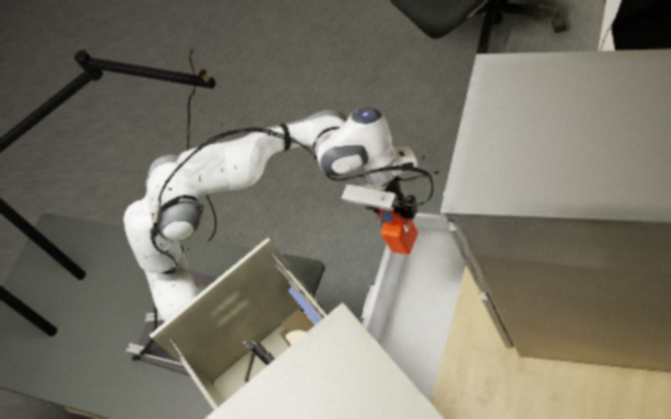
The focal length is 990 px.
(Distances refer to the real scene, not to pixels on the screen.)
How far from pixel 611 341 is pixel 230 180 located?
0.913 m

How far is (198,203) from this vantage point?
2217 millimetres

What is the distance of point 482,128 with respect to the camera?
1.915 m

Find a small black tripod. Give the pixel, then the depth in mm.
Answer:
[257,351], 2204 mm

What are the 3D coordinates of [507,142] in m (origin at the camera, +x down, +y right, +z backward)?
(-0.128, 0.328, -1.879)

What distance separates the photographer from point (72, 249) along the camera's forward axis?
3.225m

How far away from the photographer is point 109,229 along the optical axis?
126.61 inches

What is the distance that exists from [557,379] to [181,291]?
933 millimetres

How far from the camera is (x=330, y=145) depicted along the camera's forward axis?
88.10 inches

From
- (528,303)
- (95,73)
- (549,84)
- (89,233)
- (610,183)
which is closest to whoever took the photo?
(610,183)

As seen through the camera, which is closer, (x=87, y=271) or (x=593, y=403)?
(x=593, y=403)

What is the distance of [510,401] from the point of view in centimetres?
233.0

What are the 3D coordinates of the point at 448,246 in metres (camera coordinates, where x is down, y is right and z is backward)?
(0.105, 0.318, -2.769)

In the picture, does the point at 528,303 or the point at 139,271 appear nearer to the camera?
the point at 528,303

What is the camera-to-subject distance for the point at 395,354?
2.650 meters

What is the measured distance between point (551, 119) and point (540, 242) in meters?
0.235

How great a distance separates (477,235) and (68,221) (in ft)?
5.988

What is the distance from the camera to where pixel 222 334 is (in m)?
2.377
